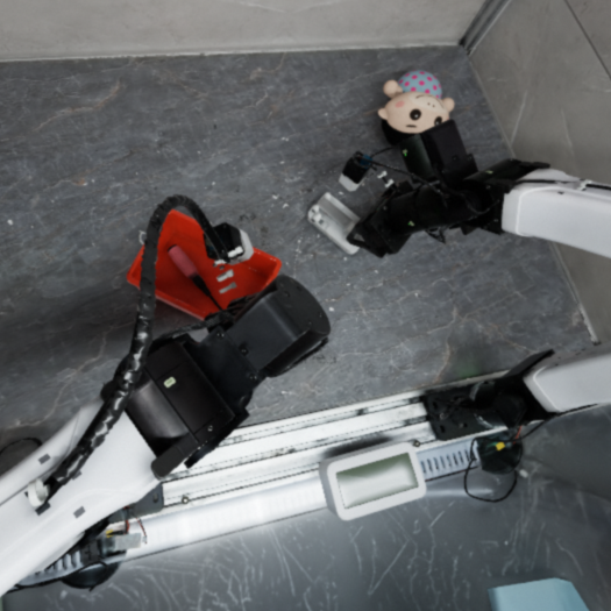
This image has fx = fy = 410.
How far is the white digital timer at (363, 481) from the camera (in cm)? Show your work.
Real span ~ 14.0 cm
Endpoints: (323, 493), (419, 466)
Apparent span = sqrt((419 - 323)**2 + (493 - 466)**2) = 100 px
Distance = focal length * real span / apparent span = 410 * 14.0 / 100 = 57.4 cm
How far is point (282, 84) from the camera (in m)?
0.833
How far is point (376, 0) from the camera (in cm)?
83.7
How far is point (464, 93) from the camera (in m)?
0.896
